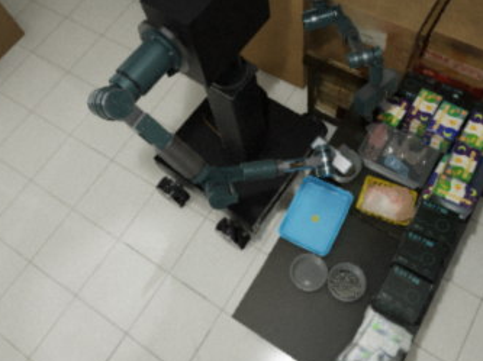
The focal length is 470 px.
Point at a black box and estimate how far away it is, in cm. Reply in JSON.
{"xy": [440, 221], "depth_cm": 145.7}
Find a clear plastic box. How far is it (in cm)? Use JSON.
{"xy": [414, 177], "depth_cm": 168.5}
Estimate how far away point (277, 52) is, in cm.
233.6
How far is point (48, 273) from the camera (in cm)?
218.1
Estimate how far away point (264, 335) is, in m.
1.497
